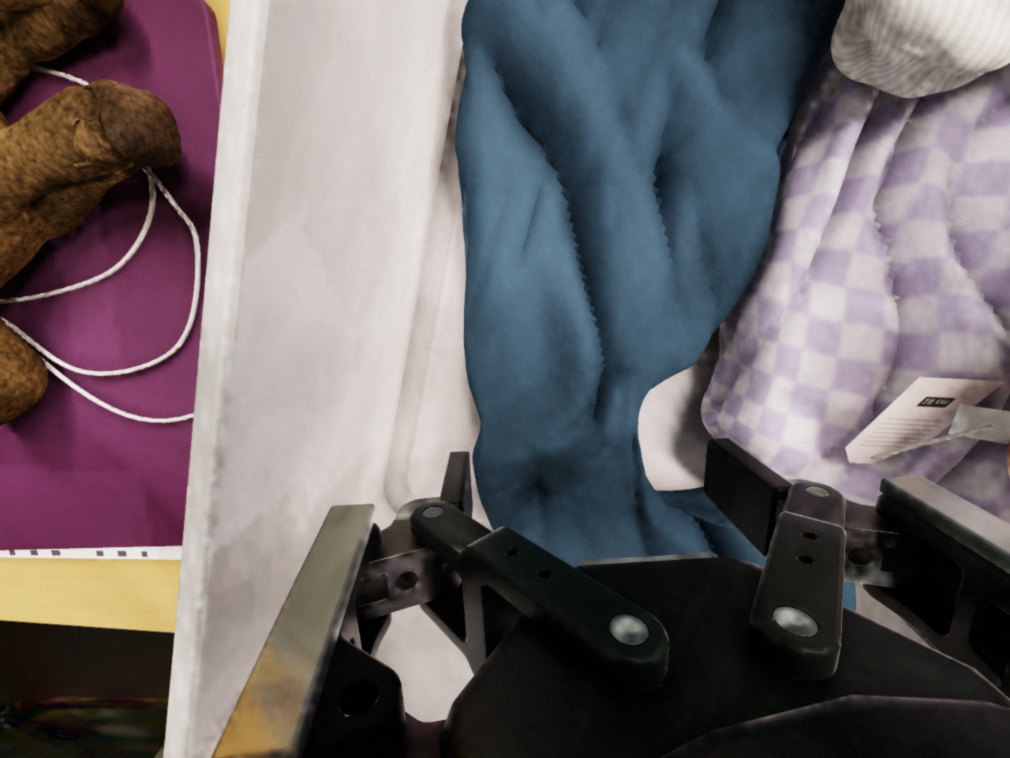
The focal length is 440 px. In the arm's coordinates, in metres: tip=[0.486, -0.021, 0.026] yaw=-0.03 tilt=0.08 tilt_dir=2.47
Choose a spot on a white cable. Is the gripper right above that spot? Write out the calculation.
White cable: at (190, 322)
Where the gripper would land: (571, 427)
Offset right in the picture: about -0.200 m
Offset up in the picture: about 0.054 m
Picture right, in the arm's axes = (cos(yaw), sin(yaw)) = (cos(-0.03), sin(-0.03)) = (1.000, -0.030)
Picture up, in the arm's axes = (-sin(yaw), cos(yaw)) = (0.030, 1.000)
Move = offset right * picture right + offset up * picture up = -0.200 * (1.000, -0.030) + 0.054 * (0.030, 1.000) = (-0.198, 0.060) m
New position = tip + move = (0.486, -0.021) + (-0.198, 0.060) = (0.288, 0.039) m
Distance to move = sqrt((-0.198)^2 + 0.060^2) = 0.207 m
Lined up (within 0.02 m)? 0.207 >= 0.02, so no
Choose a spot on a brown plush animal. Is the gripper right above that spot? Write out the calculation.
Brown plush animal: at (74, 139)
Where the gripper would land: (571, 427)
Offset right in the picture: about -0.202 m
Offset up in the picture: about 0.131 m
Picture right, in the arm's axes = (cos(yaw), sin(yaw)) = (cos(-0.03), sin(-0.03)) = (1.000, -0.030)
Picture up, in the arm's axes = (-sin(yaw), cos(yaw)) = (0.030, 1.000)
Move = offset right * picture right + offset up * picture up = -0.202 * (1.000, -0.030) + 0.131 * (0.030, 1.000) = (-0.198, 0.137) m
New position = tip + move = (0.486, -0.021) + (-0.198, 0.137) = (0.288, 0.116) m
Distance to move = sqrt((-0.198)^2 + 0.137^2) = 0.241 m
Lined up (within 0.02 m)? 0.241 >= 0.02, so no
